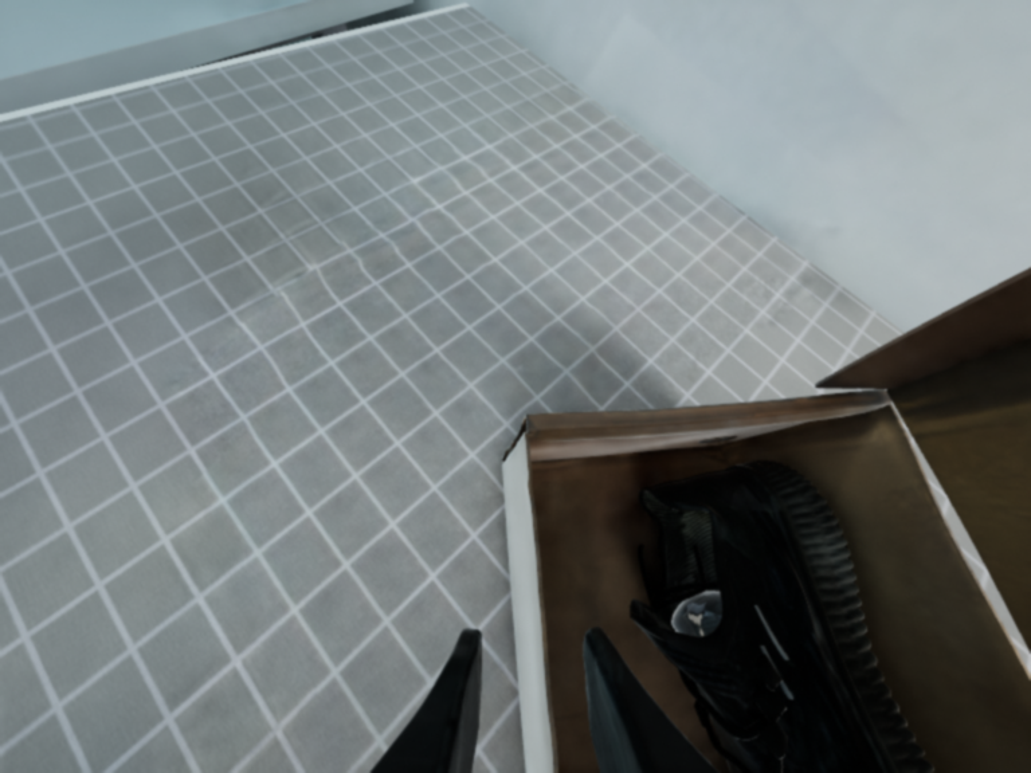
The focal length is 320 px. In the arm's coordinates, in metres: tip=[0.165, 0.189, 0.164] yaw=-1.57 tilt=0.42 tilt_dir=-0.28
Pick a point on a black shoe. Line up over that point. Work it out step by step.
Black shoe: at (794, 658)
Going straight down, the gripper lands at: (498, 574)
Error right in the image: about 0.145 m
Error up in the image: about -0.027 m
Image right, in the arm's axes = (cos(yaw), sin(yaw)) = (cos(-1.57), sin(-1.57)) = (0.001, -1.000)
Image up, in the arm's axes = (-sin(yaw), cos(yaw)) = (1.000, 0.001)
Move = error right * image right + error up * image up = 0.145 * (0.001, -1.000) + (-0.027) * (1.000, 0.001) = (-0.027, -0.145) m
New position = tip + move = (0.165, 0.189) + (-0.027, -0.145) = (0.138, 0.044) m
Length of the move = sqrt((-0.027)^2 + (-0.145)^2) = 0.147 m
Lined up to begin with (within 0.02 m)? 0.147 >= 0.02, so no
